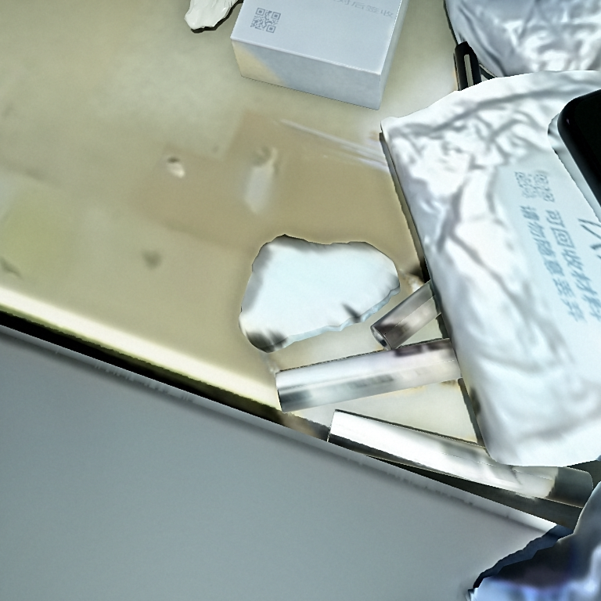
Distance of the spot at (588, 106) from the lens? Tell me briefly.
Close to 22.3 centimeters.
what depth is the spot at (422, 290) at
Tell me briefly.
About 26.0 centimeters.
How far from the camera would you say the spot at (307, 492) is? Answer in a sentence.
It's 21.4 centimeters away.
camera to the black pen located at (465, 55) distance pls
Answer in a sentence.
Its depth is about 29.3 centimeters.
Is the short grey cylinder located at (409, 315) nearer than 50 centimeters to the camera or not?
Yep.
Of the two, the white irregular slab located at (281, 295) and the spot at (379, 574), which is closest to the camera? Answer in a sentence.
The spot at (379, 574) is nearer the lens.
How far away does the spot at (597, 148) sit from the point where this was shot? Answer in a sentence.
It's roughly 21.8 centimeters from the lens.
